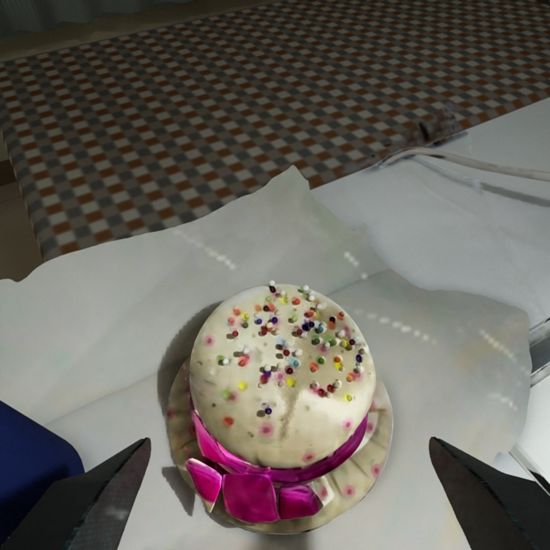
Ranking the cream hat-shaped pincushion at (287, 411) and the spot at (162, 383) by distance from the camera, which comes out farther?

spot at (162, 383)

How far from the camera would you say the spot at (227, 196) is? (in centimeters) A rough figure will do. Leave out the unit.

43

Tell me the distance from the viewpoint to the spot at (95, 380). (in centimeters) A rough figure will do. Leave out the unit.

25

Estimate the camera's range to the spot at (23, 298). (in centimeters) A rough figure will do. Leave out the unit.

26

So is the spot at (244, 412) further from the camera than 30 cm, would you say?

no

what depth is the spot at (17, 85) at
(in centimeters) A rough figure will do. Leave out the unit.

58

